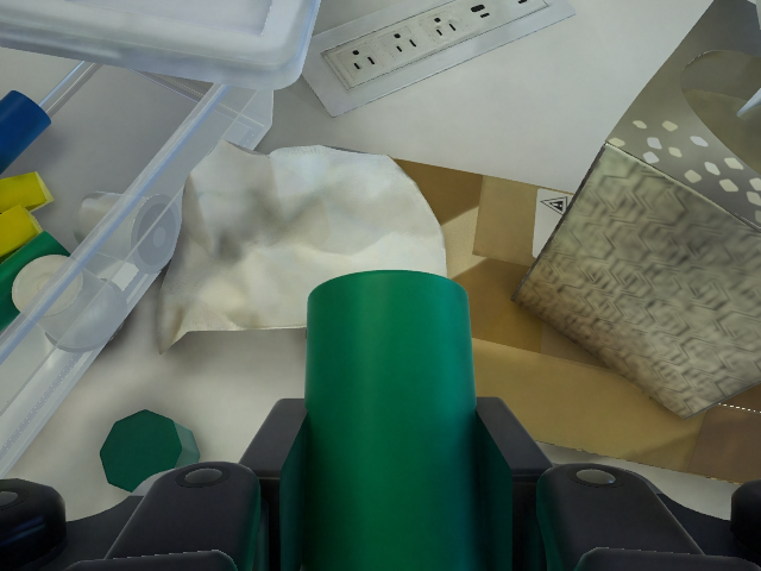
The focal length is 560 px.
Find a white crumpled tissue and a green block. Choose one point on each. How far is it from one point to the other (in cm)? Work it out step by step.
White crumpled tissue: at (288, 205), depth ≈ 31.3 cm
Green block: at (406, 452), depth ≈ 8.2 cm
Difference in the image plane ≈ 8.9 cm
Depth difference = 31.3 - 8.2 = 23.1 cm
Distance = √(difference in the image plane² + depth difference²) = √(8.9² + 23.1²) = 24.8 cm
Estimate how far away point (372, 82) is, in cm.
42.7
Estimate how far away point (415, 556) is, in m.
0.078
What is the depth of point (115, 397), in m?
0.328
